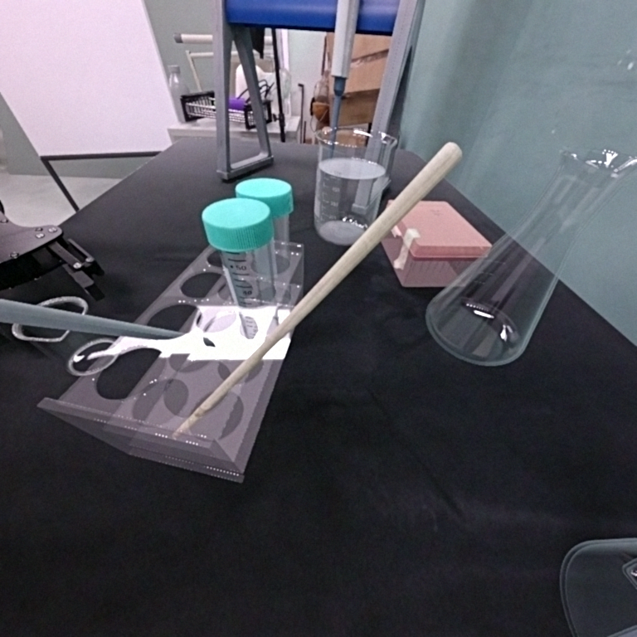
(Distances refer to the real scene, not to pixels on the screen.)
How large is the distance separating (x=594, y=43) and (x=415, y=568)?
93.1 cm

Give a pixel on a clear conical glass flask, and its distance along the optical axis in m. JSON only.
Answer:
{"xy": [508, 284], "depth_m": 0.167}

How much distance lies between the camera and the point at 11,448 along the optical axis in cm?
15.0

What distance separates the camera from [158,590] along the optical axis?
11.4cm

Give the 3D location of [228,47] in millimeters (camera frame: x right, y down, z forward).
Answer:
(-139, -417, 374)

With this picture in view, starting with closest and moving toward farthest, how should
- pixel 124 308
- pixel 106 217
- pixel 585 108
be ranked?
1. pixel 124 308
2. pixel 106 217
3. pixel 585 108

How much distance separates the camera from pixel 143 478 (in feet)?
0.469

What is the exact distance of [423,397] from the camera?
0.617 ft

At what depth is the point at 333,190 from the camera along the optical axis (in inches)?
11.07

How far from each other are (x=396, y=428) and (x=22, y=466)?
23.2 cm

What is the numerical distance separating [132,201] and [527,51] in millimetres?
1021

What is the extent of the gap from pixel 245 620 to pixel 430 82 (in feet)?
5.562

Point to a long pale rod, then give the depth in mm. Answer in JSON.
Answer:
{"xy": [451, 153], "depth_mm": 52}

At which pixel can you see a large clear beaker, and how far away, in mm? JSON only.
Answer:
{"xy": [347, 171], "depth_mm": 263}

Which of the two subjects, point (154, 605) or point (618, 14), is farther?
point (618, 14)

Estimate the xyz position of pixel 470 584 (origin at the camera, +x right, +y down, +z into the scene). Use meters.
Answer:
(0.076, 0.133, 0.121)

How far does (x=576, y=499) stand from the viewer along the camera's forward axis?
0.148 m

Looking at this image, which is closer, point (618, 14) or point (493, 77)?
point (618, 14)

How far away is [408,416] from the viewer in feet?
0.582

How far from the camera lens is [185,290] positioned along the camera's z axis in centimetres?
25.5
